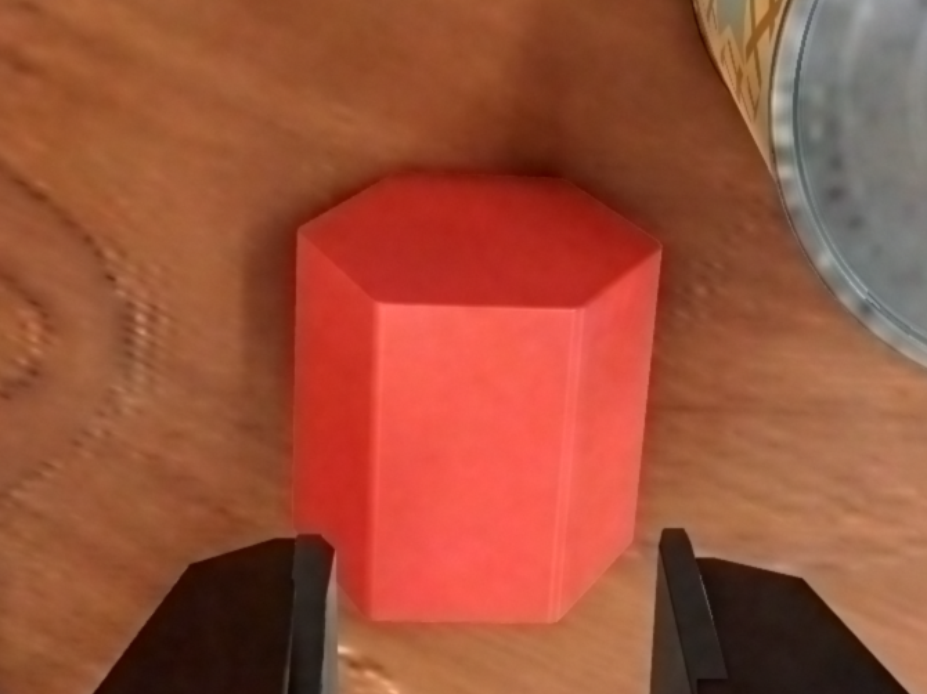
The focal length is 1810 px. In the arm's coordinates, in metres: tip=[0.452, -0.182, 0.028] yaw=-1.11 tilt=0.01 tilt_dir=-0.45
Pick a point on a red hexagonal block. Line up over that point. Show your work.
Red hexagonal block: pixel (476, 501)
Where the gripper would land: (468, 341)
Gap right in the image ≈ 0.001 m
Gap up in the image ≈ -0.020 m
Image right, in the arm's axes = (cos(yaw), sin(yaw)) = (cos(-1.11), sin(-1.11)) = (0.445, -0.896)
Image up, in the arm's axes = (-sin(yaw), cos(yaw)) = (0.896, 0.445)
Move = gap right · image right + gap up · image up = 0.001 · (0.445, -0.896) + (-0.020) · (0.896, 0.445) = (-0.017, -0.010) m
New position = tip + move = (0.452, -0.182) + (-0.017, -0.010) = (0.435, -0.192) m
Length of the move = √((-0.017)² + (-0.010)²) = 0.01972 m
Lined up before moving (within 0.02 m)? 0.01972 < 0.02, so yes
